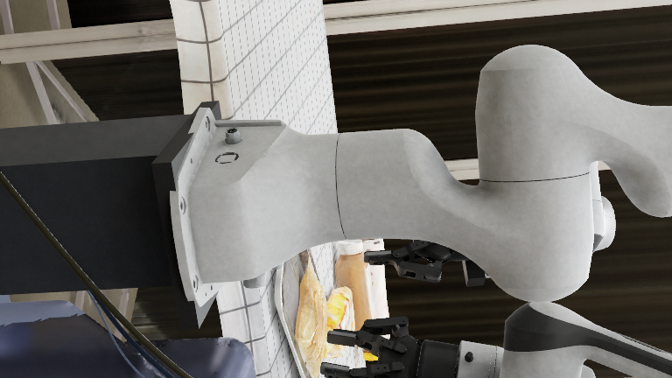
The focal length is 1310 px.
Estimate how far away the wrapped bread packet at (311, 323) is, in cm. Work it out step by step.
Actual span: about 13.8 cm
Edges: (308, 370), (315, 273)
Span in pixels = sqrt((315 - 308)^2 + (370 - 273)^2) = 97 px
Depth = focal length * actual span / span in pixels = 1310 * 13.8 / 97 = 186.4 cm
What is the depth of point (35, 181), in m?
1.310
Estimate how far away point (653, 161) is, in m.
1.265
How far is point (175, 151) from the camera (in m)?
1.234
